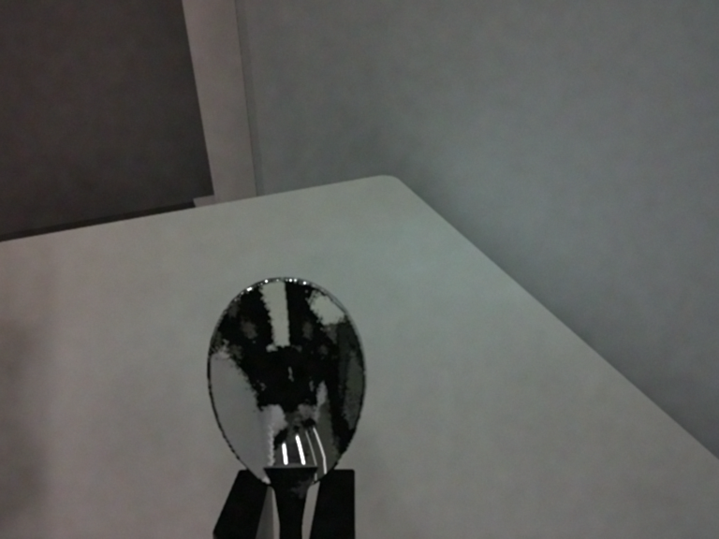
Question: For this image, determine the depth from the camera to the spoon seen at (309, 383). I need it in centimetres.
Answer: 9.4

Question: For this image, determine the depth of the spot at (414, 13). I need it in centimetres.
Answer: 61.2

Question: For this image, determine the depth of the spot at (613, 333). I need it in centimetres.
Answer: 43.5

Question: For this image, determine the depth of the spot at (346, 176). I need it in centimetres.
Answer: 94.7

